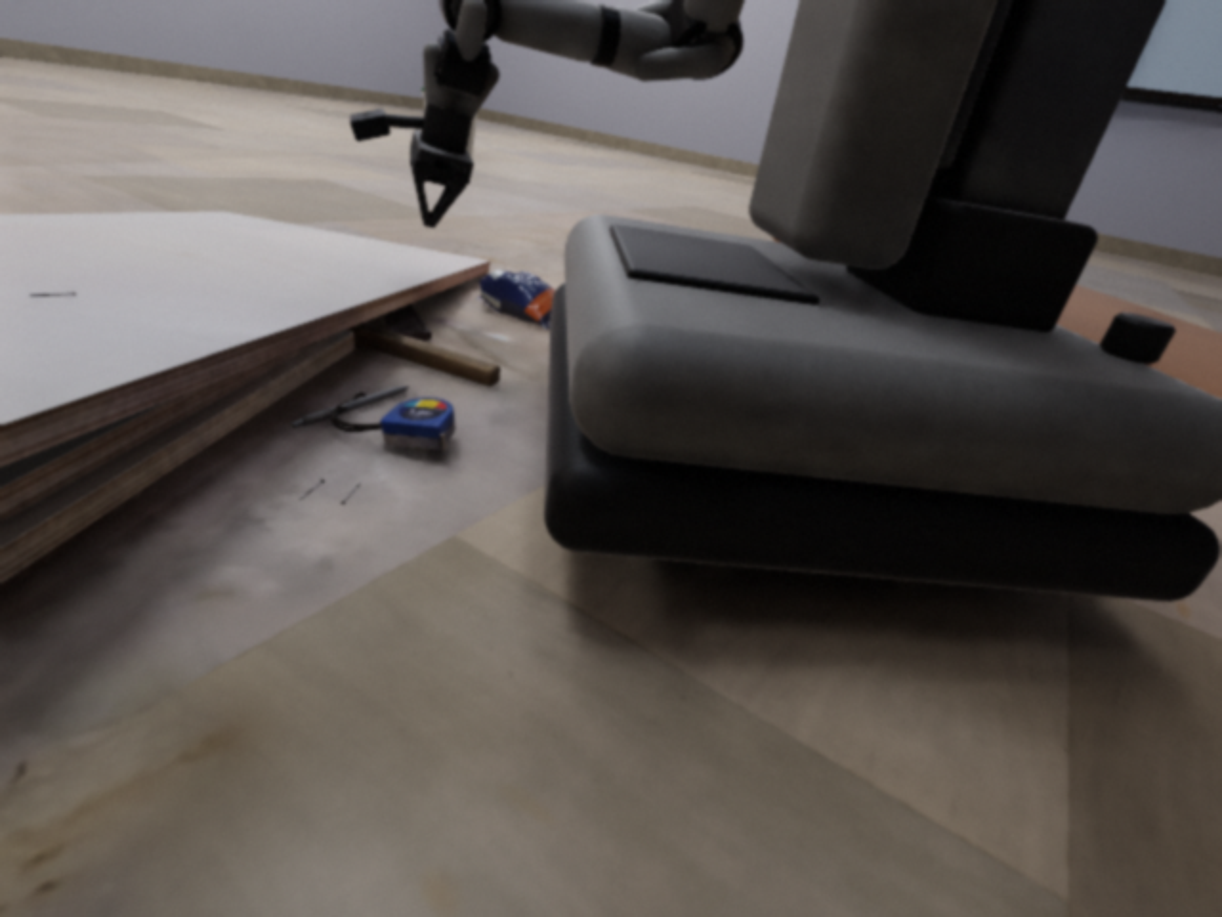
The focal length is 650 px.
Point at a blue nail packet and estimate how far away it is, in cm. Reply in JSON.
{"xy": [508, 298], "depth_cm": 98.7}
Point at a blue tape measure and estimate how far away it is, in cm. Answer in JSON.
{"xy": [421, 428], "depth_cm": 58.3}
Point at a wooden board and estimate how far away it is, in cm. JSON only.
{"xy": [241, 405], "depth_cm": 55.1}
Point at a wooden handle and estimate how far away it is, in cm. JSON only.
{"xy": [487, 377], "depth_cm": 75.0}
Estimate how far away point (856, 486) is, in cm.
42.8
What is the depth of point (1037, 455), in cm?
40.9
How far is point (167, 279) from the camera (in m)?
0.639
